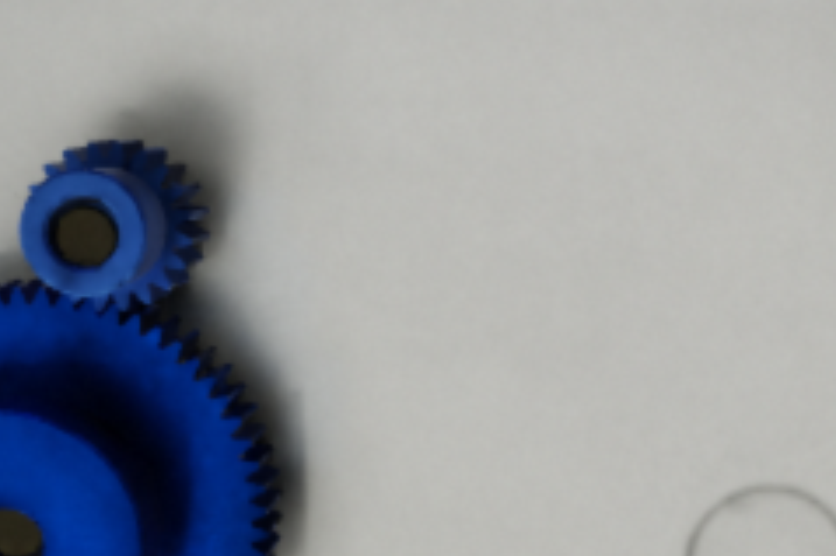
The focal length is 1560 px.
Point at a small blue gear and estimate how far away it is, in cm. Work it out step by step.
Location: (155, 239)
Opposite edges: (113, 140), (113, 303)
Apparent size = 303 - 140 = 163 px
Physical size ≈ 2.1 cm
Distance from the camera = focal length · physical size / apparent size = 1560 · 2.1 / 163 = 20.1 cm
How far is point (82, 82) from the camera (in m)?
0.208
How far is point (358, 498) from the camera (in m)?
0.218
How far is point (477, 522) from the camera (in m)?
0.218
